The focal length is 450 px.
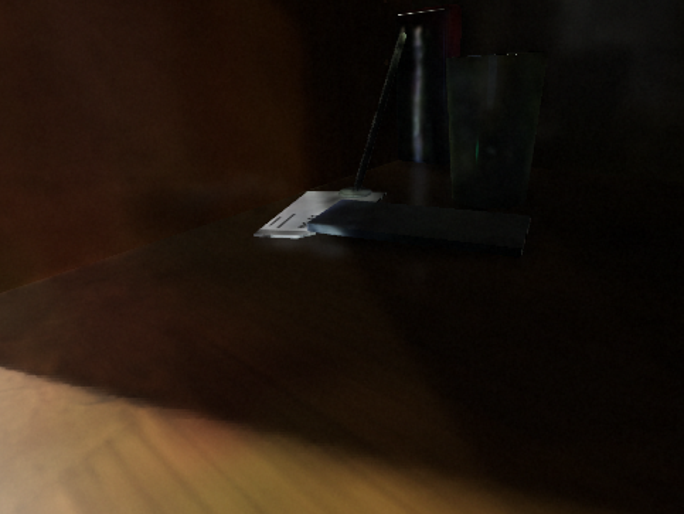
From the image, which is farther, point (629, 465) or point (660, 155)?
point (660, 155)

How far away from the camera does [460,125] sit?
0.846 feet

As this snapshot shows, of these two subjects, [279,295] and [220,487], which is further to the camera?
[279,295]

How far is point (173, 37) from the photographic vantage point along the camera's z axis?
0.228m

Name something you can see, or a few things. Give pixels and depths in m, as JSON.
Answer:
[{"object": "small glass", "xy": [487, 119], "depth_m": 0.247}, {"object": "dark booklet", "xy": [426, 227], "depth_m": 0.232}]

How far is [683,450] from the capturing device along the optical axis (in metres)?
0.112

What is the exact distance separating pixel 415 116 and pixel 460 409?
0.969ft

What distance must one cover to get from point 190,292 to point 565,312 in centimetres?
14.5

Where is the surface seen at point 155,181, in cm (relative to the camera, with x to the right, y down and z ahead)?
(-10.4, -4.3, 24.2)

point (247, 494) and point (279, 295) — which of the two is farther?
point (279, 295)

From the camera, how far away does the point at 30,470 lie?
0.366 feet

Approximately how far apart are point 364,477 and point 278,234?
0.155 meters

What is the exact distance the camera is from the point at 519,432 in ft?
0.388

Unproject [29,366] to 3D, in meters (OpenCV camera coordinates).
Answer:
(-0.105, 0.035, 0.150)

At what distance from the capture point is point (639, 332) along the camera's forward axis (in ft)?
0.505

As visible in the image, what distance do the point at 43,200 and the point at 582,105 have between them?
0.338m

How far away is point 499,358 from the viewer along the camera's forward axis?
5.68 inches

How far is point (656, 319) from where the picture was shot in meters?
0.160
